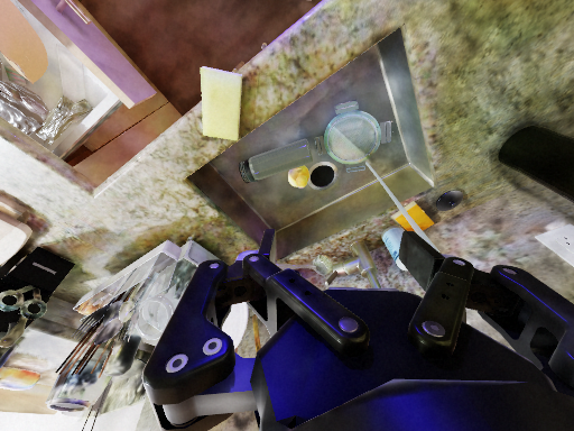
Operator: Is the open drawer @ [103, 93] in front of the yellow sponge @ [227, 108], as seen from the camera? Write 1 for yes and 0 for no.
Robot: 0
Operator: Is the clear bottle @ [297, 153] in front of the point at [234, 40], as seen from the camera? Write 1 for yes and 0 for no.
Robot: 1
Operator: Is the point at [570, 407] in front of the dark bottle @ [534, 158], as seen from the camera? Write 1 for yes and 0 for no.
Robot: 1
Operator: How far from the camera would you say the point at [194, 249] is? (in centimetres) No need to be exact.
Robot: 59 cm, roughly.
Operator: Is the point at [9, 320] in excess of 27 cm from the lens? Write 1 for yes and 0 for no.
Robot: 1
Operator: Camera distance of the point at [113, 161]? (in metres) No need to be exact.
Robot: 0.65 m or so.
